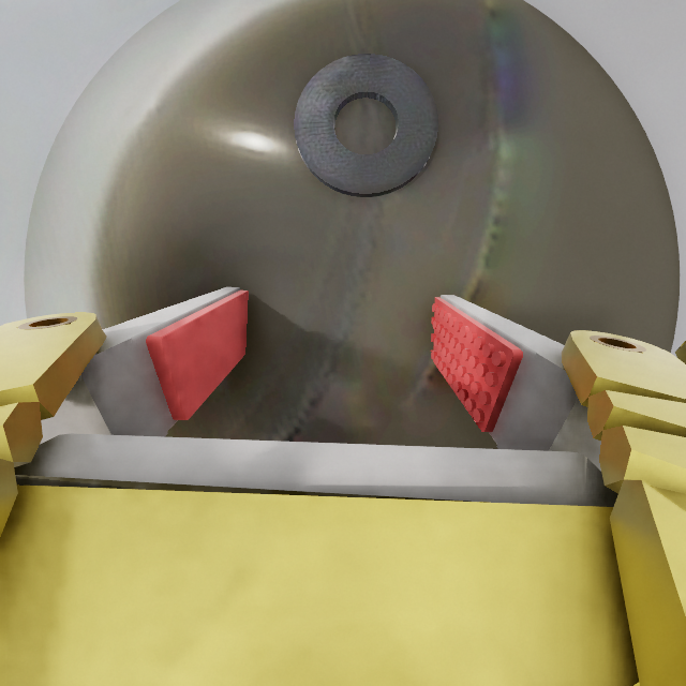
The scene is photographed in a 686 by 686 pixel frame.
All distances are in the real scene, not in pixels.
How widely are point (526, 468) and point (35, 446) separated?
1.71 inches

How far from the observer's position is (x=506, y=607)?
0.50 inches

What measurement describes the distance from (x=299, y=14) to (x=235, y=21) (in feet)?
0.081

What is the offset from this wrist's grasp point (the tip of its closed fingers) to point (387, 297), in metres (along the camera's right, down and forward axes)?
(0.018, -0.001, -0.020)

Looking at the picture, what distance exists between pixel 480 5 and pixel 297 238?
0.372 ft

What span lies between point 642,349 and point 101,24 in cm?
18.1

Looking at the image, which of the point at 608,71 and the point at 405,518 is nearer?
the point at 405,518

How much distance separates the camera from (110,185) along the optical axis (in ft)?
0.286

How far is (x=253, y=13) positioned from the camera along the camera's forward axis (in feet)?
0.291

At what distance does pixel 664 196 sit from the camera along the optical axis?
0.086 metres

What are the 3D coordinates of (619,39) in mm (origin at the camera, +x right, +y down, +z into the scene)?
(98, -108, 82)

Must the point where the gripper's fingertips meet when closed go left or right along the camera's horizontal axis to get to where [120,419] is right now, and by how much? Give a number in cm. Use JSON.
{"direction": "left", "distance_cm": 3.8}

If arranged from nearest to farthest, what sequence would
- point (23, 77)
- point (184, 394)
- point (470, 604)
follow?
point (470, 604) < point (184, 394) < point (23, 77)

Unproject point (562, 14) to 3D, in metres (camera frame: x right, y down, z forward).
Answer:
(0.082, -0.122, 0.086)

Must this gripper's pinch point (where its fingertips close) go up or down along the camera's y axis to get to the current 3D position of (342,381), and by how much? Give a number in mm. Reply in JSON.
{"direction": "down", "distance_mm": 30}

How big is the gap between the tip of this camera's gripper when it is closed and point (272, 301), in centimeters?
3.2

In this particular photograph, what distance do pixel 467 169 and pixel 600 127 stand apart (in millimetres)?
53

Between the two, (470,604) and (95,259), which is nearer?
(470,604)

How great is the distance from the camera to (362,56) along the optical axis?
0.086m

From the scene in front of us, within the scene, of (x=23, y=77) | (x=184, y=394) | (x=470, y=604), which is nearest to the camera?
(x=470, y=604)

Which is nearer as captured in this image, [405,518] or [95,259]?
[405,518]

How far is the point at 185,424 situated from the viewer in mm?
85

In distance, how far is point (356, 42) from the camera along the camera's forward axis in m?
0.088

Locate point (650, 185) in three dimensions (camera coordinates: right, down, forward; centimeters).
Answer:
(11.5, -5.9, 8.7)

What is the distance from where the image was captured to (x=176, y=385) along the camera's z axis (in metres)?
0.050

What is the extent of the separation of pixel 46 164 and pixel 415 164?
13.8cm

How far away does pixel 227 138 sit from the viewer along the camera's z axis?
88 millimetres
